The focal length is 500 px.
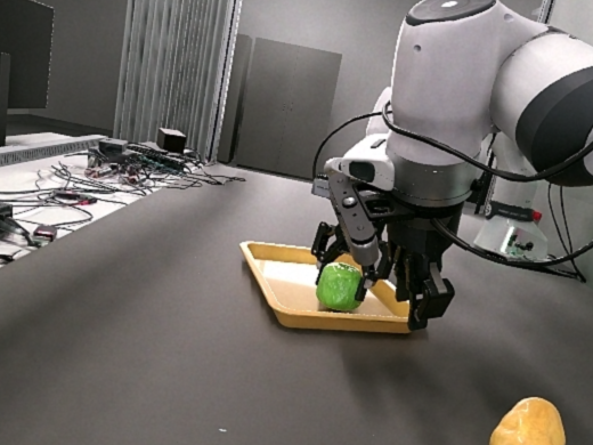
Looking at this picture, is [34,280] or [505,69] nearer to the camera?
[505,69]

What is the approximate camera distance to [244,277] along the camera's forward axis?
0.91m

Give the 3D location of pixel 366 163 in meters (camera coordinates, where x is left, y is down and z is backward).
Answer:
(-0.070, -0.058, -0.499)

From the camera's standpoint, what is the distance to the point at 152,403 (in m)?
0.51

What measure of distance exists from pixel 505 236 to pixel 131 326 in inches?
42.91

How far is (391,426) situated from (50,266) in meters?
0.56

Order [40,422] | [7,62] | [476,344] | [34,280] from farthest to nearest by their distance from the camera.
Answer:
[7,62] > [476,344] > [34,280] > [40,422]

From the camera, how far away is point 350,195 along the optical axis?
52.1 centimetres

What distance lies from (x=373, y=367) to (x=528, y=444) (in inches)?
9.20

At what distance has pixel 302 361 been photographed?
655mm

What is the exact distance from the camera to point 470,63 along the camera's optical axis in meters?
0.40

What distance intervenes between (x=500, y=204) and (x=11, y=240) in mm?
1194

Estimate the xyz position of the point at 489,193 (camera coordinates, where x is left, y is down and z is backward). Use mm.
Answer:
(-809, -122, -2099)

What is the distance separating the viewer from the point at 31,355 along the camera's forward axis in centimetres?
55.4

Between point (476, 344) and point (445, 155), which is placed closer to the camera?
point (445, 155)

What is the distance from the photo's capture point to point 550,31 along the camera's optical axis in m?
0.42

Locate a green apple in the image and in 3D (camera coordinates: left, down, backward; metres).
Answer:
(332, 291), at (-0.056, 0.108, -0.787)

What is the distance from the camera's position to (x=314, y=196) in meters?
1.83
